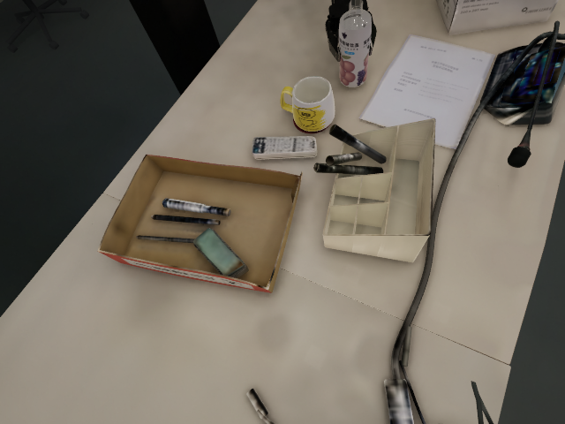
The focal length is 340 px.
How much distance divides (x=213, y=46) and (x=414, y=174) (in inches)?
33.12

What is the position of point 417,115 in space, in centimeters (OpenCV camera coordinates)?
(29.6, -21.2, 75.2)

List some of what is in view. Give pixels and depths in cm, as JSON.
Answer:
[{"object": "white paper sheets", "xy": [418, 66], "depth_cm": 82.0}, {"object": "black cable", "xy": [395, 360], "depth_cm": 53.2}, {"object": "white remote control", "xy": [272, 144], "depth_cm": 74.6}, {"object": "white mug", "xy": [305, 111], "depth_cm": 71.3}, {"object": "white bottle", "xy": [357, 26], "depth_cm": 68.1}]

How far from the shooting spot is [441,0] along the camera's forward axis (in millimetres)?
877

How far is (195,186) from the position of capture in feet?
2.468

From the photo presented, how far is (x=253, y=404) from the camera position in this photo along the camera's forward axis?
0.536m

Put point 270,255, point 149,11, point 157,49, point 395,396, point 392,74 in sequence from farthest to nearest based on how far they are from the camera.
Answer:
point 157,49 → point 149,11 → point 392,74 → point 270,255 → point 395,396

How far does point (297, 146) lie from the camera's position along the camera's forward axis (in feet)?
2.408

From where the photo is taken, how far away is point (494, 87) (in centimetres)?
71.6

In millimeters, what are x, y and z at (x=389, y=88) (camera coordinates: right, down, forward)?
(251, -288, 800)

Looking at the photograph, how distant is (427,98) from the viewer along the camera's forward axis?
30.34 inches

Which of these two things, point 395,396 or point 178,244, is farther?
point 178,244

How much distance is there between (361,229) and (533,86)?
457mm

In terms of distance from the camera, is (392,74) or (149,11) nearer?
(392,74)

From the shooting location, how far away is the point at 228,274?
0.612 metres

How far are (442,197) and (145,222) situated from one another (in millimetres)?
603

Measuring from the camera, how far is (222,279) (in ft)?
1.983

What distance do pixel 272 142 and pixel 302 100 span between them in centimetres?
13.1
